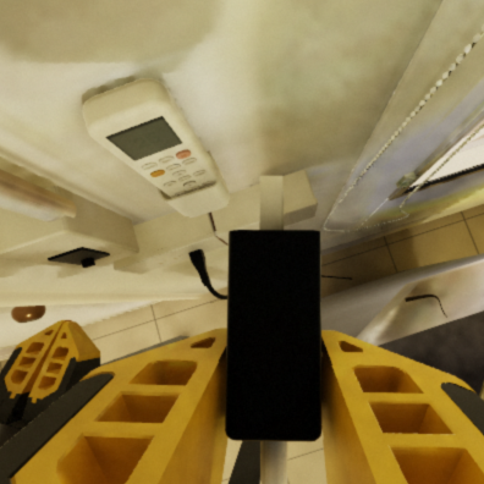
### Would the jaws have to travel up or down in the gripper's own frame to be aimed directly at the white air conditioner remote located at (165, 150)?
up

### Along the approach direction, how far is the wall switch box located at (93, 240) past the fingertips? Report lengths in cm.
17.1

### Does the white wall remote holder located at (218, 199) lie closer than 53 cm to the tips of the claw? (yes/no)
Yes.

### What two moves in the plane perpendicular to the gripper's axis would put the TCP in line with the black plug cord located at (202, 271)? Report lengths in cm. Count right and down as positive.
[-9.9, 15.9]

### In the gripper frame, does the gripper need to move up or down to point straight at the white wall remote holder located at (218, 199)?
down

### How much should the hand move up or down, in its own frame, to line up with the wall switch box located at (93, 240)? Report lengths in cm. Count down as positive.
6.2

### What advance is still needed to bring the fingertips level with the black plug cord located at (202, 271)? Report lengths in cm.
26.7

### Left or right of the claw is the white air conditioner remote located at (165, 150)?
left

